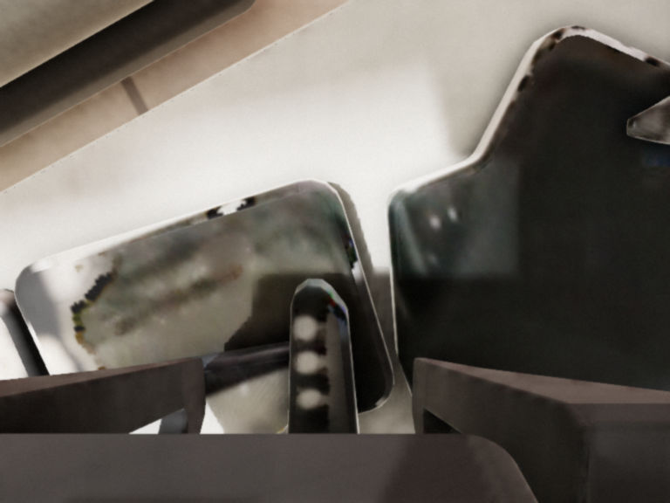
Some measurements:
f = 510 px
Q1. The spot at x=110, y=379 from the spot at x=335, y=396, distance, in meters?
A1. 0.056 meters

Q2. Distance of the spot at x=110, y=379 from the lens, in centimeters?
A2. 7.5 centimeters

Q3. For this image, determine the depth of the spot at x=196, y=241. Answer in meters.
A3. 0.128 meters

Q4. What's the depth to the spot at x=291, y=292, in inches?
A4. 5.1 inches

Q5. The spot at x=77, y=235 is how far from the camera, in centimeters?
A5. 13.9 centimeters

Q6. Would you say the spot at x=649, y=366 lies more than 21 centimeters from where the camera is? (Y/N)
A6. N

